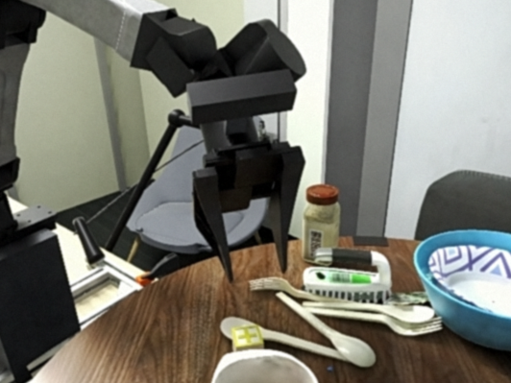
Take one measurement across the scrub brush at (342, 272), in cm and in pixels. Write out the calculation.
Actual size ~ 9.7 cm
Endpoints: (310, 267), (390, 280)
Apparent size = sqrt((390 - 310)**2 + (280 - 267)**2) = 81 px
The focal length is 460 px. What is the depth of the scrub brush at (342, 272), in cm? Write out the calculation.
Distance from the camera = focal length * actual size / apparent size = 460 * 9.7 / 81 = 55.1 cm
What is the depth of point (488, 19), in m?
1.605
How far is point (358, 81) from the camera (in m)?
2.063
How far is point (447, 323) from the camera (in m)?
0.507
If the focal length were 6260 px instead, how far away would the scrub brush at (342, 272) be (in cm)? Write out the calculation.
Distance from the camera = focal length * actual size / apparent size = 6260 * 9.7 / 81 = 749.7 cm
